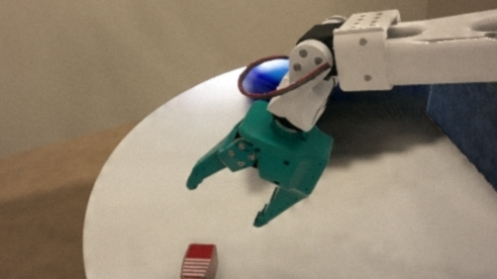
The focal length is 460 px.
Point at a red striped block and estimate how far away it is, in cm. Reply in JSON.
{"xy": [197, 268], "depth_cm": 36.1}
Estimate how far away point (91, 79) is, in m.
2.08
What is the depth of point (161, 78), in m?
2.24
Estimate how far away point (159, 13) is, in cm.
212.6
